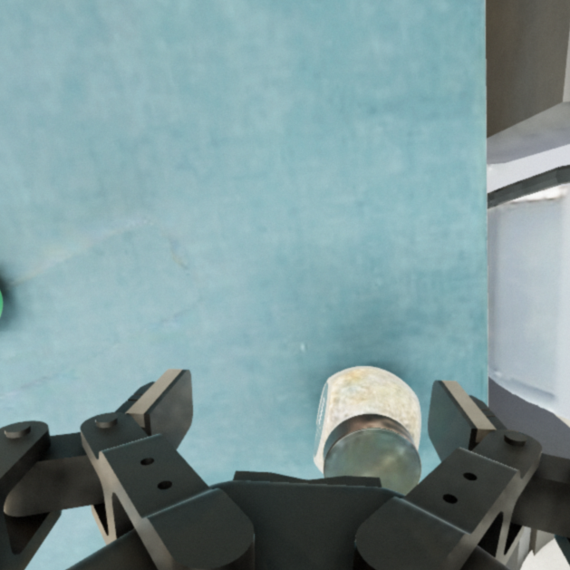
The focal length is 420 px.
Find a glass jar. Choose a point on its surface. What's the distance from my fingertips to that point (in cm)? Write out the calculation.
Where the fingertips would meet: at (311, 393), depth: about 15.5 cm
Glass jar: at (393, 397), depth: about 29.7 cm
Forward = object depth - fingertip depth = 29.7 - 15.5 = 14.2 cm
Right of the fingertips: about 6.1 cm
Down from the fingertips: about 2.1 cm
Total distance = sqrt(forward^2 + right^2 + down^2) = sqrt(14.2^2 + 6.1^2 + 2.1^2) = 15.6 cm
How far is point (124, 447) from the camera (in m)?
0.084
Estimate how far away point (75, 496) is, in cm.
10.1
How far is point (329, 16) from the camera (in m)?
0.291
